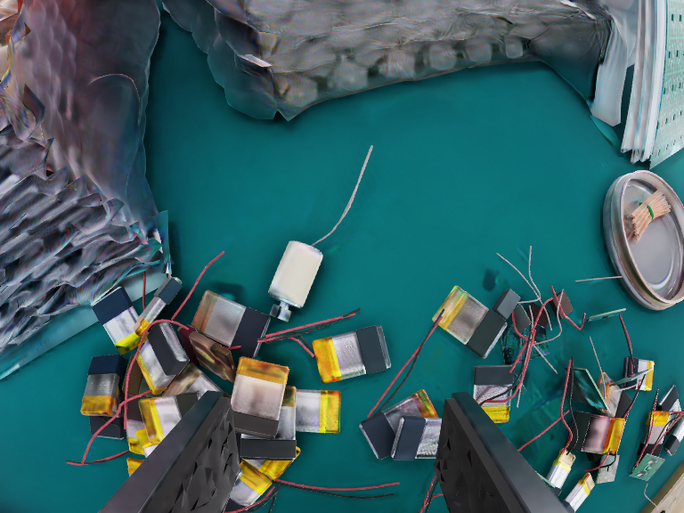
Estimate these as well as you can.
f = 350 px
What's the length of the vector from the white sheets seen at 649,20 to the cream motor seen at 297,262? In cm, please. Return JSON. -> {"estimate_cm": 24.6}
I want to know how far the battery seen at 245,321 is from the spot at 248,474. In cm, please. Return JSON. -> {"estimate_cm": 7.0}
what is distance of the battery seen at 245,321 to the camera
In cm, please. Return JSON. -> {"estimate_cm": 14.4}
